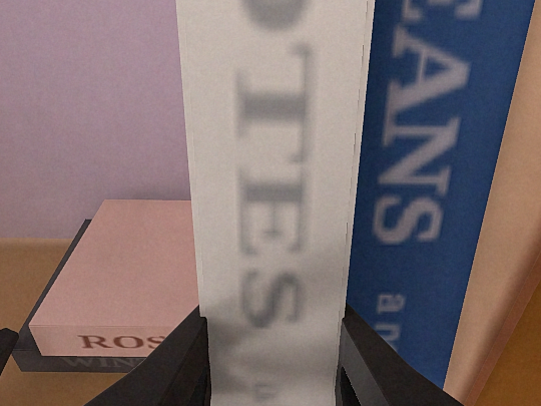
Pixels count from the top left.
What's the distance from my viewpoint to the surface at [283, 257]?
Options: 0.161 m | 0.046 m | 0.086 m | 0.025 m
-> 0.086 m
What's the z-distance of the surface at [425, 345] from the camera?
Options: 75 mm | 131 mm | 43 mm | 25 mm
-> 131 mm
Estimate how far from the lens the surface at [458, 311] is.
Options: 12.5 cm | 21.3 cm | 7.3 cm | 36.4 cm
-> 12.5 cm
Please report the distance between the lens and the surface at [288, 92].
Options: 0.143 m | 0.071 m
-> 0.071 m
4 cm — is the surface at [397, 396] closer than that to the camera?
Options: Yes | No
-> No
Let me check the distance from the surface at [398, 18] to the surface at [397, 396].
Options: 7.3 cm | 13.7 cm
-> 7.3 cm
